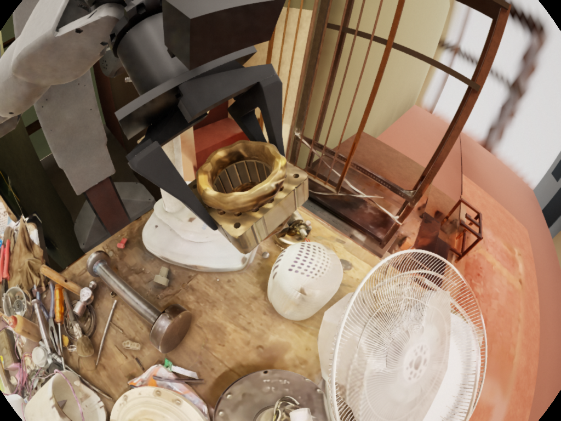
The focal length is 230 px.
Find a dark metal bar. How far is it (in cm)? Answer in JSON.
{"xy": [166, 339], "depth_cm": 28.2}
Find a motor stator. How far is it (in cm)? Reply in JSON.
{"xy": [246, 195], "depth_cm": 13.7}
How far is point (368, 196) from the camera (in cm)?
136.6
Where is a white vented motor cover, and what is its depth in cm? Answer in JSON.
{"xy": [317, 283], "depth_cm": 30.8}
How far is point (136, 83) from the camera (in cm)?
11.6
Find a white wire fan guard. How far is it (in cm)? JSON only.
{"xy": [404, 346], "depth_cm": 33.4}
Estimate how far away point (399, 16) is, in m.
0.636
